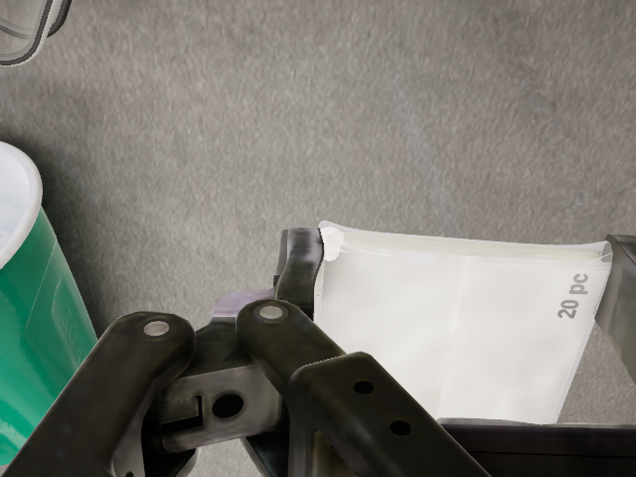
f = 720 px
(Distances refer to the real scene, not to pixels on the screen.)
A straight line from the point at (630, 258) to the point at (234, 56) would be 16.1 centimetres long.
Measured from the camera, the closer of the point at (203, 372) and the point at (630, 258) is the point at (203, 372).
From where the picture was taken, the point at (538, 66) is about 25.3 centimetres away.
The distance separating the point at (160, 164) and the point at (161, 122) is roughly 1.9 centimetres.
